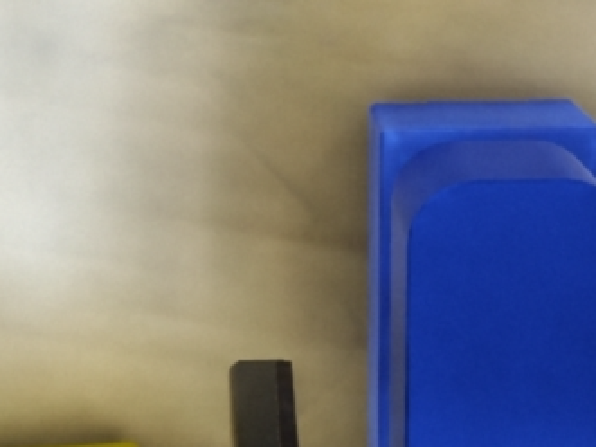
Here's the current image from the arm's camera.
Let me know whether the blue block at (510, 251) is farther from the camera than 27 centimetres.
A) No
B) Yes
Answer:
A) No
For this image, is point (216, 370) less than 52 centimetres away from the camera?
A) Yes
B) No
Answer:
A) Yes
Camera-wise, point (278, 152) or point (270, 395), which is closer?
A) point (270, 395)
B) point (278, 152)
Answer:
A) point (270, 395)
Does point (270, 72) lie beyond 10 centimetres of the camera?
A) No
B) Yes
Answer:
B) Yes
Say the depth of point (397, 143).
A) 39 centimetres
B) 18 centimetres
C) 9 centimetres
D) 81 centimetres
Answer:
B) 18 centimetres
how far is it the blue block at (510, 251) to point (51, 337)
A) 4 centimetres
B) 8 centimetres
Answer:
B) 8 centimetres
